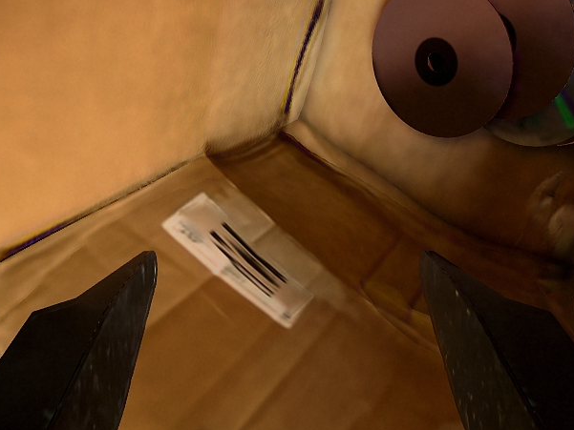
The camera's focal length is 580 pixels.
**Question:** Pixel column 407, row 418 is how far from the camera? Reply in plain English.
**Answer:** It's roughly 31.2 cm from the lens.

**Question:** Please compute the straight-line distance between pixel column 558, row 62 and pixel column 218, row 279. Reply in plain English.
**Answer:** Close to 25.8 cm.

**Question:** Which one is closer up, pixel column 558, row 62 or pixel column 420, row 93? Reply in plain English.
**Answer:** pixel column 558, row 62

**Question:** the depth at pixel column 310, row 215? Reply in plain English.
**Answer:** Depth: 41.8 cm.

**Question:** Which is farther from the spot the photo was taken from, pixel column 218, row 279 or pixel column 278, row 7? Reply in plain English.
**Answer:** Pixel column 278, row 7 sits farther back.

